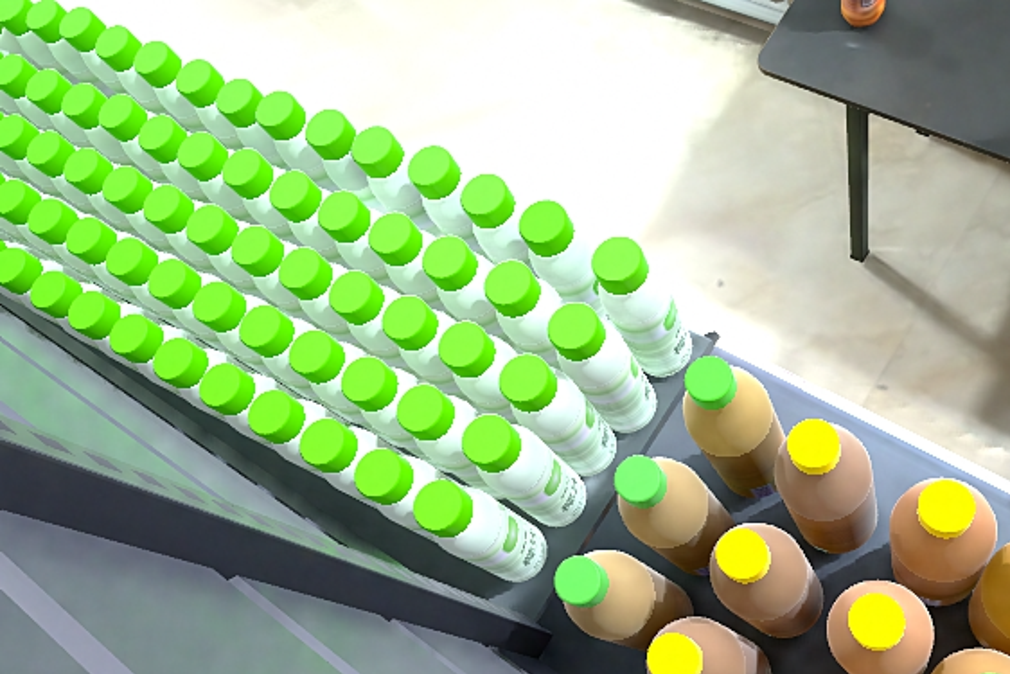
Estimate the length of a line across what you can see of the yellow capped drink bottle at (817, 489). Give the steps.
Real size ≈ 6.4 cm
Edge pixels: (785, 506), (871, 463)
Size in pixels = √((871 − 785)² + (506 − 463)²) = 96 px
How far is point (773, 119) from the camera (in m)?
2.460
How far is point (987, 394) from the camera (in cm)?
210.8
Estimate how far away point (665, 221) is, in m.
2.462
